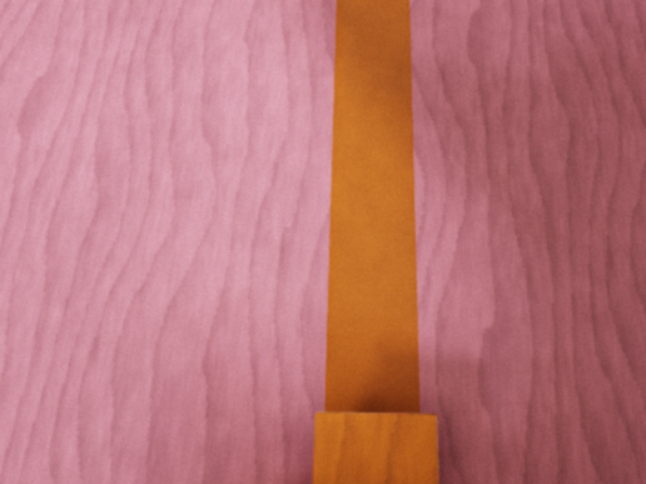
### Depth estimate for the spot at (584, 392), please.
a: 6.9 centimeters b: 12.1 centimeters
b

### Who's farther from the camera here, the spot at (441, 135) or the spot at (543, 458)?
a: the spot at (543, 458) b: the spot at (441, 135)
b

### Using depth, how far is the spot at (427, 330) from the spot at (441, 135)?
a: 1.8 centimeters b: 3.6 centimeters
b

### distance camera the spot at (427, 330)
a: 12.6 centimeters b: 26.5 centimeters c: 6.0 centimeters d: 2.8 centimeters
a

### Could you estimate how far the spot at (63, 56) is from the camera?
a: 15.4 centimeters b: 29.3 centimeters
a

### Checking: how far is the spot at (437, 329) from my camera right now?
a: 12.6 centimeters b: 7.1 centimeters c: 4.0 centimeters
a

